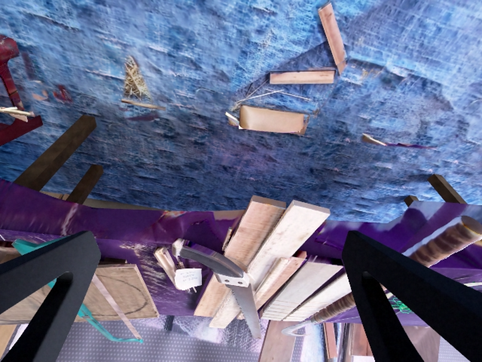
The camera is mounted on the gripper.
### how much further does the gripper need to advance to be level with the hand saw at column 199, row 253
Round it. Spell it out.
twenty-two centimetres

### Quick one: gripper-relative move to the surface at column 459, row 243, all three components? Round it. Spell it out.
thirty-two centimetres right, seventeen centimetres down and seventeen centimetres forward

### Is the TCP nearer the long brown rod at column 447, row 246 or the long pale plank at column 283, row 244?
the long pale plank

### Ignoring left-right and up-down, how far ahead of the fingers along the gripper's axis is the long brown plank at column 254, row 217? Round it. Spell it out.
twenty centimetres

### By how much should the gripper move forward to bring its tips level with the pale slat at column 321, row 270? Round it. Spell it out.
twenty-three centimetres

